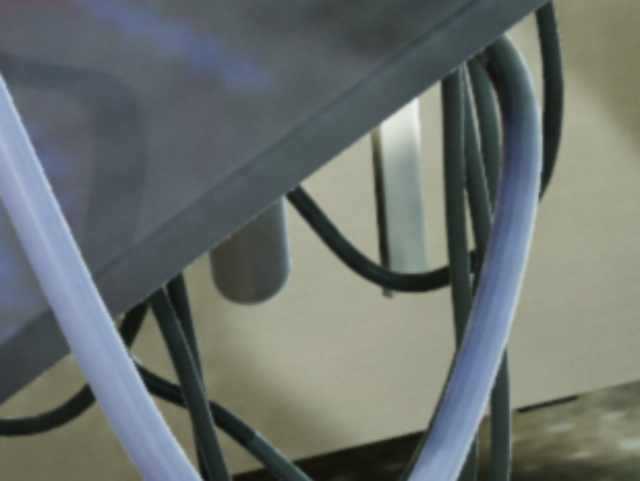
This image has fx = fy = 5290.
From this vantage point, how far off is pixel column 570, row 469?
8.1 feet or so.
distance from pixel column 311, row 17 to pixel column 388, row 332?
3.2 feet or so.
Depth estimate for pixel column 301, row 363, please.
7.6 feet or so.
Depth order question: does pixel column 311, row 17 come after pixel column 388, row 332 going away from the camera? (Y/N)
N
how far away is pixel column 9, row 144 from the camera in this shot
Around 4.0 feet.
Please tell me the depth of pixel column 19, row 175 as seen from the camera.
Approximately 4.0 feet.
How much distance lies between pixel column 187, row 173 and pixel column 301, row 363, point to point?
My estimate is 3.4 feet.
